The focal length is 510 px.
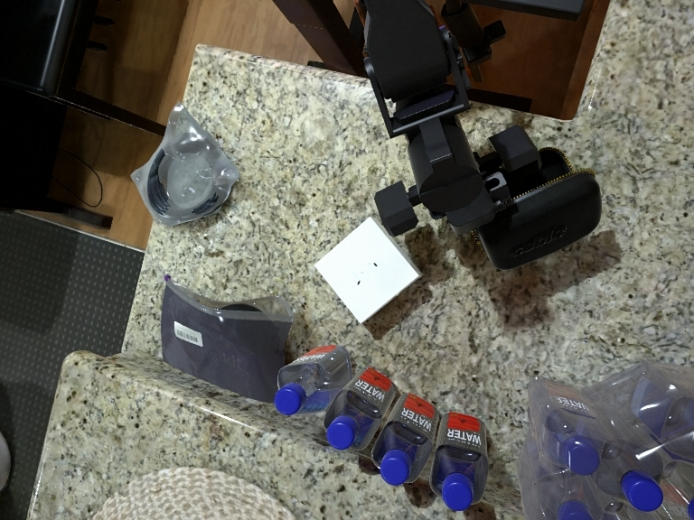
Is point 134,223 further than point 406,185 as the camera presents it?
Yes

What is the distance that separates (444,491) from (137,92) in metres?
1.708

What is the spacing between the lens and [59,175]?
1.846 m

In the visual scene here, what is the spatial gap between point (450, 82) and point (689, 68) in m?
0.956

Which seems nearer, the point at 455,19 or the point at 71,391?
the point at 71,391

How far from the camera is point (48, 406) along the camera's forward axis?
1869 mm

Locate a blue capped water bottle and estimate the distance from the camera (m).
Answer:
(411, 423), 0.577 m

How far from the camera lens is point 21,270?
6.203ft

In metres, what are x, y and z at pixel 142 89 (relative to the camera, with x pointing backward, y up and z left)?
(-1.759, 0.587, 0.704)

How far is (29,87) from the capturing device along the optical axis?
4.128 ft

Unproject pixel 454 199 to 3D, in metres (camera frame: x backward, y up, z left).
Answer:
(-0.455, 0.054, -0.098)

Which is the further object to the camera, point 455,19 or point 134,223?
point 134,223

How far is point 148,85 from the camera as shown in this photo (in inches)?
69.01

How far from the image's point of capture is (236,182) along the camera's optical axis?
75.0cm

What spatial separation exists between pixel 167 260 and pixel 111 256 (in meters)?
1.158

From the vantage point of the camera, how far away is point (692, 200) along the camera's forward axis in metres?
0.604

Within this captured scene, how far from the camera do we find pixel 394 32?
16.32 inches

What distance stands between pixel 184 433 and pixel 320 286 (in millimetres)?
258

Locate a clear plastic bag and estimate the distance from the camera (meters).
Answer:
(189,160), 0.731 meters
